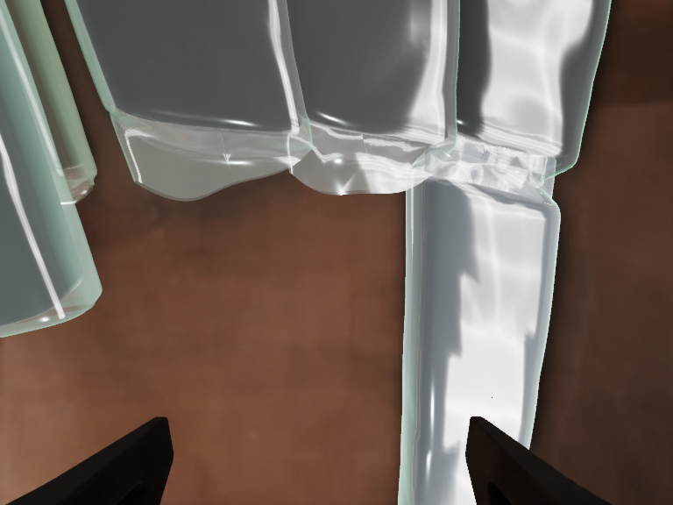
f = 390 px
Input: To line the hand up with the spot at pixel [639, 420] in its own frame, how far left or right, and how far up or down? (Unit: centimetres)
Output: right 10.3 centimetres; down 1.3 centimetres
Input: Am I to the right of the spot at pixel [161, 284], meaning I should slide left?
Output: yep
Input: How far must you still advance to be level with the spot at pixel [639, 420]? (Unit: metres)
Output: 0.019 metres
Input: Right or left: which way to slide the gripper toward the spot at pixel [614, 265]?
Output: right
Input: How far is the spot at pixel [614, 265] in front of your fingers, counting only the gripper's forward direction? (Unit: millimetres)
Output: 41 millimetres
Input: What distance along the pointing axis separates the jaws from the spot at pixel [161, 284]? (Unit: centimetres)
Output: 5.1 centimetres
